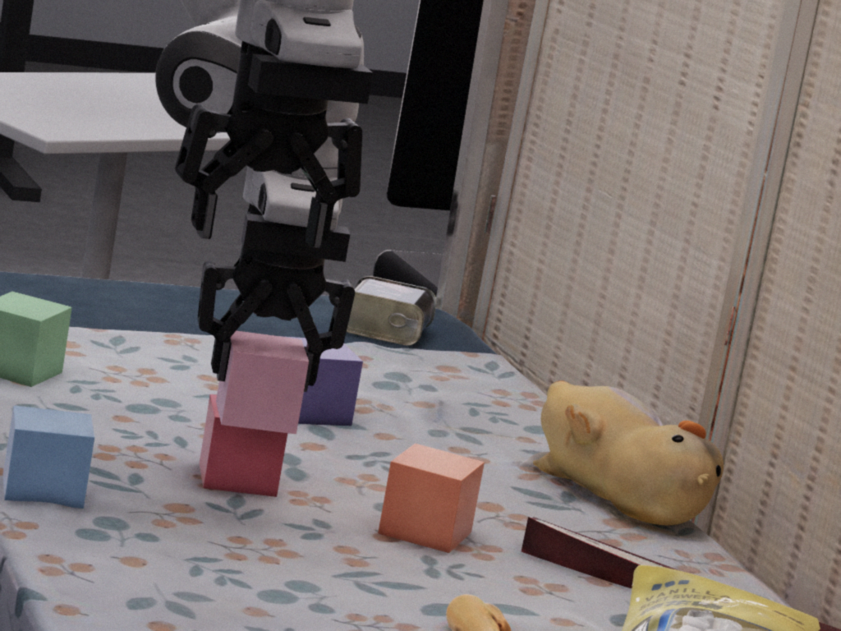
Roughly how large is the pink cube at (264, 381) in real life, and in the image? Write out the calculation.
True size ≈ 7.1 cm
Opposite edges: (226, 377), (304, 387)
Apparent size = sqrt((304 - 226)^2 + (387 - 377)^2) = 79 px
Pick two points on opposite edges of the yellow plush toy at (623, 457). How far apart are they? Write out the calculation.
True size ≈ 10.2 cm
Opposite edges: (605, 499), (647, 405)
Apparent size = sqrt((647 - 605)^2 + (499 - 405)^2) = 103 px
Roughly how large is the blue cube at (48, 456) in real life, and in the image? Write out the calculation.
True size ≈ 7.9 cm
Opposite edges: (6, 452), (91, 461)
Apparent size = sqrt((91 - 6)^2 + (461 - 452)^2) = 85 px
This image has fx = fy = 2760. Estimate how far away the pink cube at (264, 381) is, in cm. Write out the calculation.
Depth = focal length * true size / apparent size = 2760 * 7.1 / 79 = 248.1 cm
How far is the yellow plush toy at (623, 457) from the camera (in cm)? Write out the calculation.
Depth = focal length * true size / apparent size = 2760 * 10.2 / 103 = 273.3 cm
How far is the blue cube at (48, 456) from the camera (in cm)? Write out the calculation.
Depth = focal length * true size / apparent size = 2760 * 7.9 / 85 = 256.5 cm
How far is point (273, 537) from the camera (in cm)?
248.1
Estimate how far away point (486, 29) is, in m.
3.31
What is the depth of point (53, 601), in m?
2.24
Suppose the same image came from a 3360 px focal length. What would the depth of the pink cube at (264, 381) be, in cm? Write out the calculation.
Depth = focal length * true size / apparent size = 3360 * 7.1 / 79 = 302.0 cm
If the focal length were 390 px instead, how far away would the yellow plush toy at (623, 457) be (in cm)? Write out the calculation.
Depth = focal length * true size / apparent size = 390 * 10.2 / 103 = 38.6 cm
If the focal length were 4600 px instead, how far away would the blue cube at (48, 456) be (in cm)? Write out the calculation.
Depth = focal length * true size / apparent size = 4600 * 7.9 / 85 = 427.5 cm
